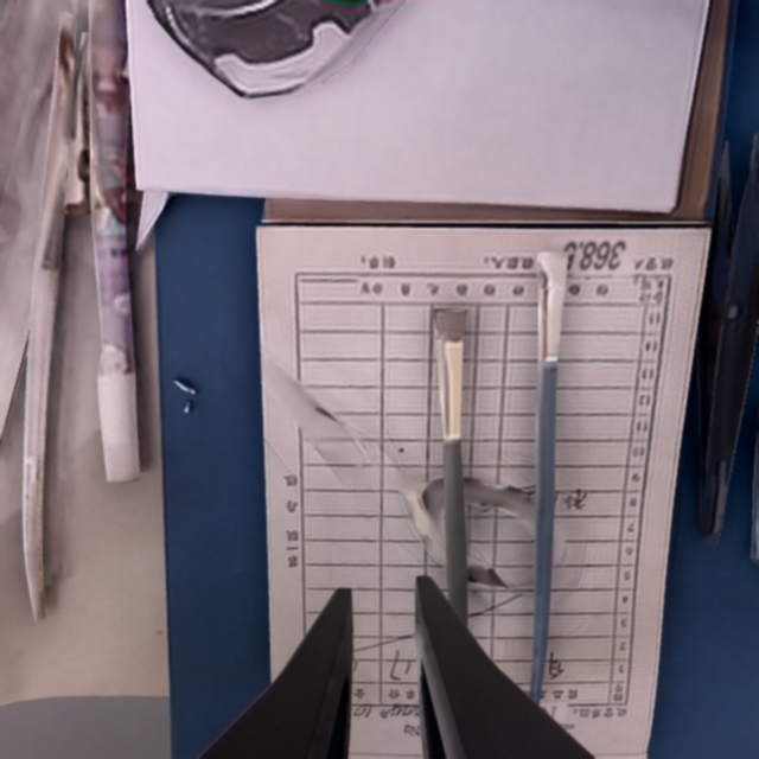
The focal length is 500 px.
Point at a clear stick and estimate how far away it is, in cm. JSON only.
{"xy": [45, 275], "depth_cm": 14.3}
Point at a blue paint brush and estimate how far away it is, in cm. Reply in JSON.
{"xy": [548, 351], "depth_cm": 13.9}
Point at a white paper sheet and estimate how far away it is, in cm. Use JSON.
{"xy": [155, 206], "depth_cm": 14.2}
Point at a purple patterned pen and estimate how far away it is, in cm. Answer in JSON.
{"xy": [113, 265], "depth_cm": 14.3}
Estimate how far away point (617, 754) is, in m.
0.166
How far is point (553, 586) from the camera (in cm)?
15.7
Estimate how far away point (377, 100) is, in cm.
13.3
